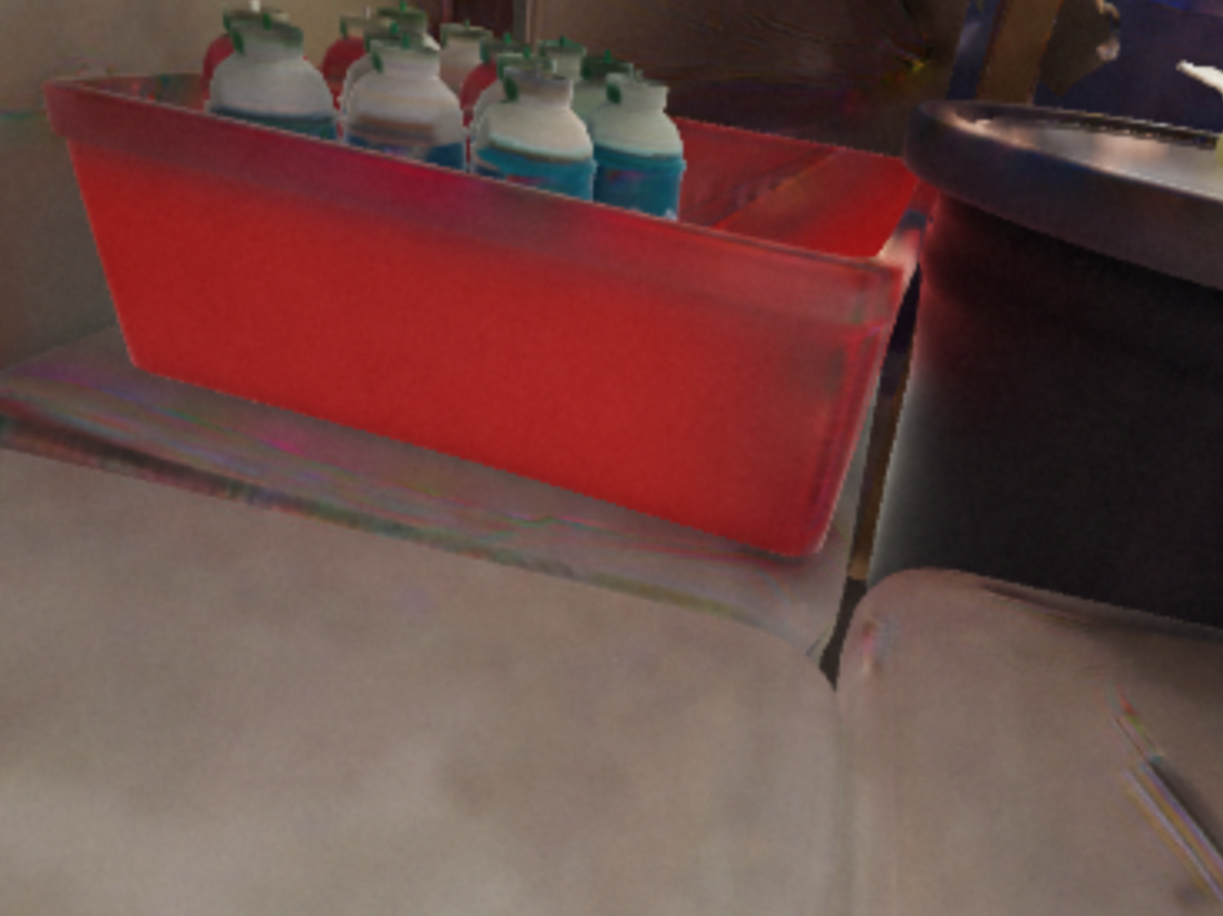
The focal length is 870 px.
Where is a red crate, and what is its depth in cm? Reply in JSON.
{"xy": [788, 328], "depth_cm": 38.2}
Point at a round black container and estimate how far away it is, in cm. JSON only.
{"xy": [1198, 208], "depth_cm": 39.1}
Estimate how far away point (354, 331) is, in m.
0.454
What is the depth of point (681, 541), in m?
0.440
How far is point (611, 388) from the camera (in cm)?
42.3
